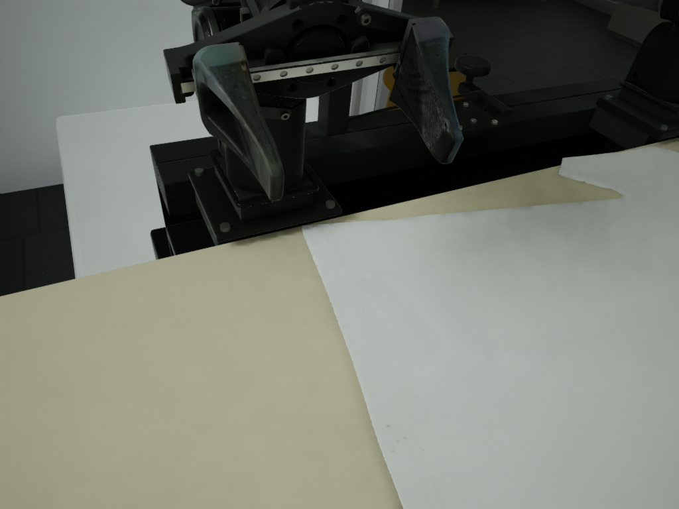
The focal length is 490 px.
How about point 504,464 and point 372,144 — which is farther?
point 372,144

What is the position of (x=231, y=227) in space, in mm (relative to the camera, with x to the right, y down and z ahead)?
(-97, -24, 443)

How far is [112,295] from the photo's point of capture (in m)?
0.397

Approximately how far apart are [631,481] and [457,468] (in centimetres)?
11.3

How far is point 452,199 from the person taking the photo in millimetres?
538

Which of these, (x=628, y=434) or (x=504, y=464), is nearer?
(x=504, y=464)

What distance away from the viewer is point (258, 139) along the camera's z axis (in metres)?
0.227

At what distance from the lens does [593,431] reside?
1.117ft

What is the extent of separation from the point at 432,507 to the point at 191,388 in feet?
0.575

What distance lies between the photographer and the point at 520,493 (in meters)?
0.304

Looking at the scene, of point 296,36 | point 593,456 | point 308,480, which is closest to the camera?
point 296,36

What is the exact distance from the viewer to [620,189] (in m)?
0.579

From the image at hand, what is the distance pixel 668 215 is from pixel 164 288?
53.4 cm

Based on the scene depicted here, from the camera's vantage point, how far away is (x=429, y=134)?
0.274 metres

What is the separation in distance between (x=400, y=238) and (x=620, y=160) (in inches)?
13.98

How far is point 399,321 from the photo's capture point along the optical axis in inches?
15.74

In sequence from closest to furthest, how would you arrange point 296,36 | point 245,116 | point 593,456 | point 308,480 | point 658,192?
point 245,116 → point 296,36 → point 308,480 → point 593,456 → point 658,192

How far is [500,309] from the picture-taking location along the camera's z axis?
41.8cm

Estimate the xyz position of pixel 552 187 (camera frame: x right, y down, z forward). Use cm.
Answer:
(24.8, -7.9, 57.4)

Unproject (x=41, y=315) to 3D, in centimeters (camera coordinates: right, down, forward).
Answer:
(-22.9, 4.7, 37.7)

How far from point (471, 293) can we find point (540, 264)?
87 millimetres

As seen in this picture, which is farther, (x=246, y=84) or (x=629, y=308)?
(x=629, y=308)

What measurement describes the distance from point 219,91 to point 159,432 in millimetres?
217
